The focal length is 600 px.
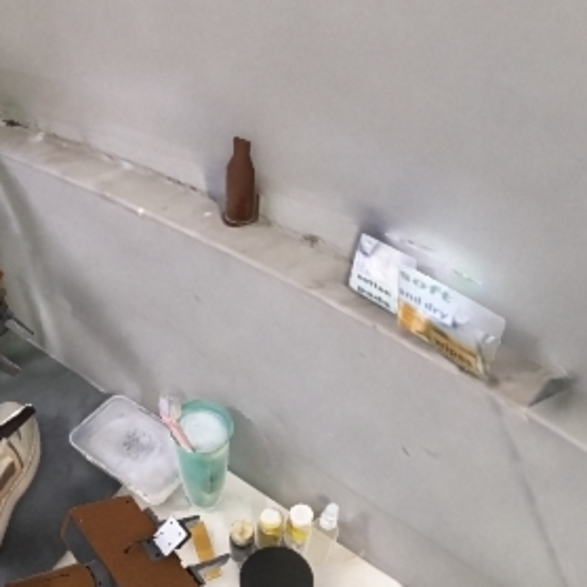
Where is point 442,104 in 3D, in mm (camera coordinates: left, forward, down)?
(-112, 435, -148)

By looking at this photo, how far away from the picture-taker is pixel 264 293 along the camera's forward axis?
0.582m

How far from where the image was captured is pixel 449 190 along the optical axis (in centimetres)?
47.3

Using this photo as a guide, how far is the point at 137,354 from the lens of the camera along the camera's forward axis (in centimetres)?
80.4

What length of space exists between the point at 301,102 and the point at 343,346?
0.743 ft

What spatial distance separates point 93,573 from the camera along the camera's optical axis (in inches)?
19.75

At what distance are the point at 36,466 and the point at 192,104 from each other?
1.890 ft

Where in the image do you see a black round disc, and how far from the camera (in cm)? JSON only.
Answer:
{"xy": [261, 581], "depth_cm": 68.7}

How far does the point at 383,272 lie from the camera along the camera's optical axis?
1.719 feet

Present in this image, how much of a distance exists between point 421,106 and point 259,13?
155 millimetres

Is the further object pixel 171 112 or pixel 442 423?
pixel 171 112

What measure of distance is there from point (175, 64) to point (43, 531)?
633 millimetres

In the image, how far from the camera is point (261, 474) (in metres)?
0.797

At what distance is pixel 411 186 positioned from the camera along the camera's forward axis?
1.614 ft

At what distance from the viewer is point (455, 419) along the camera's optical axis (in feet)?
1.717

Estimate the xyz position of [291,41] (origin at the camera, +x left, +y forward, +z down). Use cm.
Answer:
(-0.1, 47.3, -21.3)
